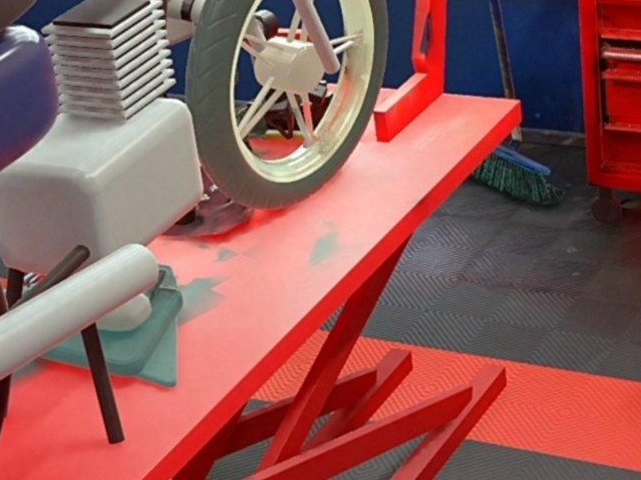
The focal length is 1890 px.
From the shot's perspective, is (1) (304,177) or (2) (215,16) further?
(1) (304,177)

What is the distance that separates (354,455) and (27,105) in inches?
48.85

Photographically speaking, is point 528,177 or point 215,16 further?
point 528,177

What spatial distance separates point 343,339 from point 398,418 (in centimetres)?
27.2

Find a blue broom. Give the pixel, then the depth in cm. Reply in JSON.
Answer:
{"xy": [529, 180], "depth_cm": 521.6}

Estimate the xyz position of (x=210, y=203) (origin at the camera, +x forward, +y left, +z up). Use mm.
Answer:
(3889, 225, 75)

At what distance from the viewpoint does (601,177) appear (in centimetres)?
494.1

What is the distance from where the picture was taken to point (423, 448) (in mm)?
4101

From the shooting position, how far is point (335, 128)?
3893mm

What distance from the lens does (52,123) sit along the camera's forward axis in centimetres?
291.1

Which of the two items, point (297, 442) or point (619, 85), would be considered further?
point (619, 85)

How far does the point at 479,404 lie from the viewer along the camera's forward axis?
4256 mm

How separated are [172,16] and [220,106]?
523 millimetres

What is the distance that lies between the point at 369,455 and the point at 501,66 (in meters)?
1.598

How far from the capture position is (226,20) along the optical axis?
3509 millimetres

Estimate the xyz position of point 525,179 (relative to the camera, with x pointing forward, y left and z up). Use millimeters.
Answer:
(5227, -564, 166)

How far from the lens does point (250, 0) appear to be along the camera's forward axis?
3532 mm

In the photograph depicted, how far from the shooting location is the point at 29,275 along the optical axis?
3.657m
